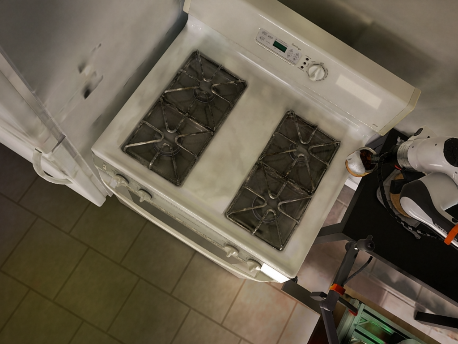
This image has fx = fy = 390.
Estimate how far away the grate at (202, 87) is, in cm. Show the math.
True span ≈ 22.0 cm
Edges: (178, 71), (231, 108)
Apparent span = √((231 − 178)² + (108 − 71)²) = 65 px
Distance = focal length × true span / apparent span = 390 × 22.0 / 65 = 132.0 cm
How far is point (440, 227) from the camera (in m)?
0.92
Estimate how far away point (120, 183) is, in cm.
128.4
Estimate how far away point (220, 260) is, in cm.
134.9
